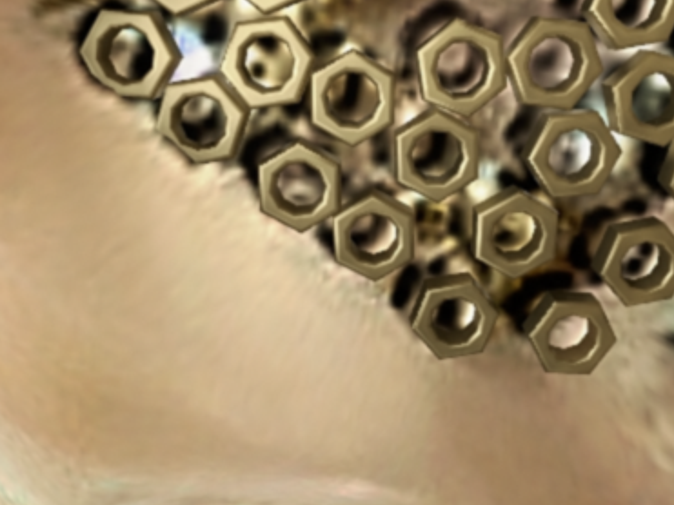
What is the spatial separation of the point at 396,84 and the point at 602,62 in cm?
2.0

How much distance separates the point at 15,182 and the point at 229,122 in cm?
2.2

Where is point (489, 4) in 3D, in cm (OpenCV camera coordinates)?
(1.5, -2.4, 7.6)

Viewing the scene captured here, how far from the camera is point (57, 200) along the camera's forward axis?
0.062 m

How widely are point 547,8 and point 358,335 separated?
36mm

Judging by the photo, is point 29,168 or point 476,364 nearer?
point 29,168

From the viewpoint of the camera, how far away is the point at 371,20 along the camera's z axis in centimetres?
7.7

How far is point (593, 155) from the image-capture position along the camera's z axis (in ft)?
0.256

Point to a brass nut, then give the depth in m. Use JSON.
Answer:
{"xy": [100, 31], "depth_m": 0.074}

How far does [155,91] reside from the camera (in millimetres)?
75

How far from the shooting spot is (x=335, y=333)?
0.077 meters

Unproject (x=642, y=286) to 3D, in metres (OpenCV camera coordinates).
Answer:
(0.031, 0.003, 0.080)

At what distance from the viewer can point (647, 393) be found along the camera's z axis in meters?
0.080

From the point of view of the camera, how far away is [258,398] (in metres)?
0.064

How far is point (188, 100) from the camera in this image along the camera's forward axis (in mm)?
78

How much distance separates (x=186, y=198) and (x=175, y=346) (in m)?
0.017
